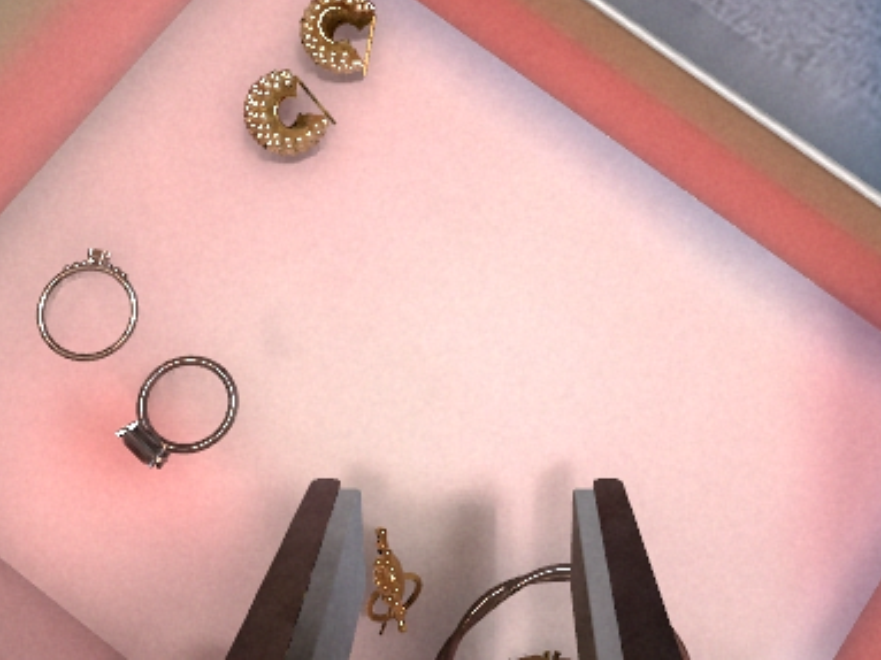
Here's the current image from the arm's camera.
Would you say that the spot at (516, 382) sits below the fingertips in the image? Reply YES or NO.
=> NO
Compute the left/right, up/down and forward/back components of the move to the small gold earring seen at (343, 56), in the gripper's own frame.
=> left: 2.9 centimetres; up: 6.4 centimetres; forward: 7.8 centimetres
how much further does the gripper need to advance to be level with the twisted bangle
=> 3.0 centimetres
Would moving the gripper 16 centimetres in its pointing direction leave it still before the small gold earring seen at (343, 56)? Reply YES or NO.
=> NO
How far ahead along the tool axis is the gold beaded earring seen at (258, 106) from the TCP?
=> 6.8 centimetres
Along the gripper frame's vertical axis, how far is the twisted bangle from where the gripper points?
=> down: 4.4 centimetres
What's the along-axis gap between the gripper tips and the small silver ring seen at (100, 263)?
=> 6.1 centimetres
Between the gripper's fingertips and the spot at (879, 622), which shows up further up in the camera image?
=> the gripper's fingertips
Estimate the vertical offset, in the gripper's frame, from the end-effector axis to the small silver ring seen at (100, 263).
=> up: 2.3 centimetres
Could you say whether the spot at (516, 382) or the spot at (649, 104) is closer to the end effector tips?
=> the spot at (516, 382)
